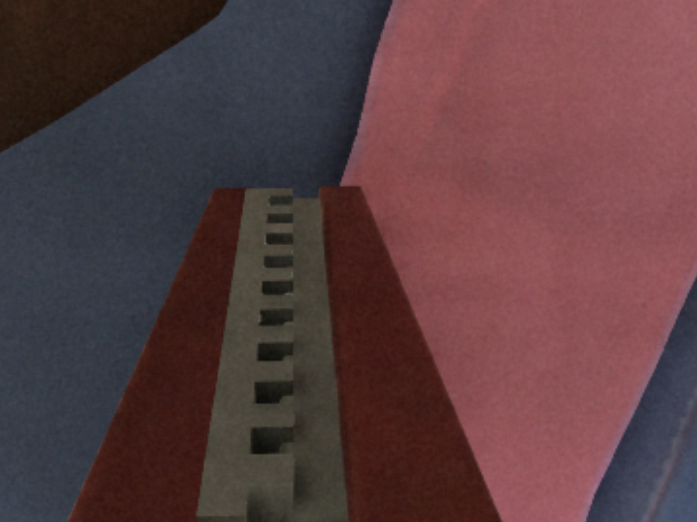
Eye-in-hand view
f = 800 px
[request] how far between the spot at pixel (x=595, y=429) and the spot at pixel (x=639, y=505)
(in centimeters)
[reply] Approximately 1.9 centimetres.
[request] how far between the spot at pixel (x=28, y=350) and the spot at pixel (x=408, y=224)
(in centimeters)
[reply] Approximately 6.3 centimetres.
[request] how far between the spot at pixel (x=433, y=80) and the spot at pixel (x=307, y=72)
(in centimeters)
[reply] Approximately 1.8 centimetres.
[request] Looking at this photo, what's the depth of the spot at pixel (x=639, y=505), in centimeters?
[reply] Approximately 13.5 centimetres.
